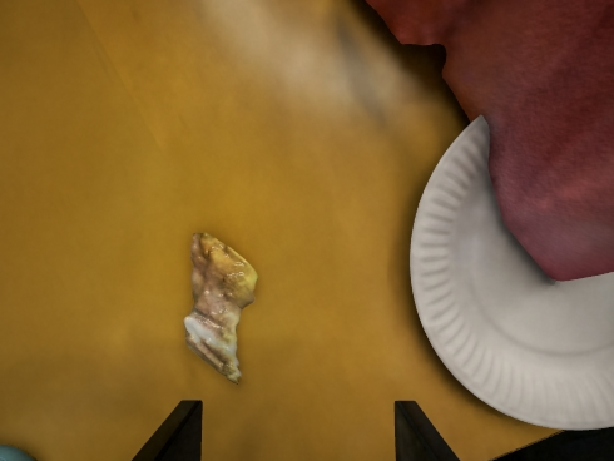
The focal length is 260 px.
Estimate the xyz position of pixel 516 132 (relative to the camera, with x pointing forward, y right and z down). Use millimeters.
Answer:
(147, 116, -55)

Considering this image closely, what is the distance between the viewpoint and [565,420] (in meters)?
0.17

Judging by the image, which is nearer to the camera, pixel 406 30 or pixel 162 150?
pixel 406 30

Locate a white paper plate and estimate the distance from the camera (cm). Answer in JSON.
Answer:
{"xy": [538, 348], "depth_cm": 18.4}

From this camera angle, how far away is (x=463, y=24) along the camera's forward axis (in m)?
0.14

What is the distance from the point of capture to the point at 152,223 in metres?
0.18

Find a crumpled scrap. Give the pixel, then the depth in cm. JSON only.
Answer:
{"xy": [232, 277], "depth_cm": 17.3}

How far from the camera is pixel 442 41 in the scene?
0.502 feet

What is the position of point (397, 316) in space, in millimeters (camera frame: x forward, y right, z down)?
(184, 63, 59)

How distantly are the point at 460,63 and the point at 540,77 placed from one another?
0.133 feet

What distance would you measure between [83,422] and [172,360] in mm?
82

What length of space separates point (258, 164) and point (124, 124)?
0.306 feet

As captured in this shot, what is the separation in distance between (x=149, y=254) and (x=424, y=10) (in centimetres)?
22.2

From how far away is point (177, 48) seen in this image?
0.17 metres

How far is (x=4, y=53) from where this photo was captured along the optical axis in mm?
172

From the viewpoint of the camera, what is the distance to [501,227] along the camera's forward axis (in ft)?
0.58

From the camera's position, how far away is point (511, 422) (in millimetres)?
190
